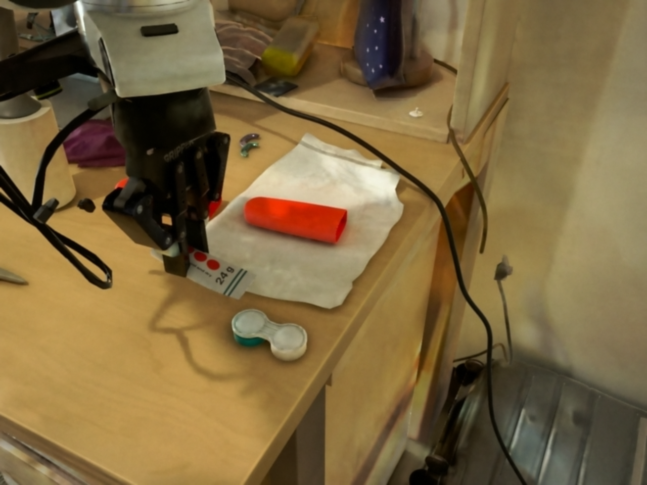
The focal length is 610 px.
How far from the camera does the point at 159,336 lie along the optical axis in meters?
0.509

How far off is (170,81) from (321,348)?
0.826ft

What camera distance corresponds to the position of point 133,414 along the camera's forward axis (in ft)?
1.464

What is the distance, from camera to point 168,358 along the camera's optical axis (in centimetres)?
48.9

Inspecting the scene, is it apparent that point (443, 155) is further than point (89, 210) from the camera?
Yes

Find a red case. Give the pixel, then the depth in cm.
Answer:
[314, 215], 61.2 cm

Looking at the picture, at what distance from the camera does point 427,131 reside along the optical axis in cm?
78.6

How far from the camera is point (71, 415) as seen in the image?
0.445 m

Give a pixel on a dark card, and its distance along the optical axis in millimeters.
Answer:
(284, 87), 880 millimeters

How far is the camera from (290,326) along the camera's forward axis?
50.3cm

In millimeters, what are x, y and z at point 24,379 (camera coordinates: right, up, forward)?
(-232, -107, 471)

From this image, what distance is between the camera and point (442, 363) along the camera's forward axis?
3.818 feet

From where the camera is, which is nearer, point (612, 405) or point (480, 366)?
point (612, 405)

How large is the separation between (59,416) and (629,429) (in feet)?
3.224

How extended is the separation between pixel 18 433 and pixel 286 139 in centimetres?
47.6

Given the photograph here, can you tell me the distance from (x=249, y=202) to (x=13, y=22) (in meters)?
0.273

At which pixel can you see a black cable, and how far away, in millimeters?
[380,154], 679 millimeters

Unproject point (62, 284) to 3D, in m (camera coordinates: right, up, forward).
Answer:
(-0.241, -0.039, 0.561)

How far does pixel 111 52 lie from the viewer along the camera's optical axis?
33.8cm

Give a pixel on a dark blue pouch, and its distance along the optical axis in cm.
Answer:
(385, 20), 79.3 cm

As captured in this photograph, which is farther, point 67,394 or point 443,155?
point 443,155
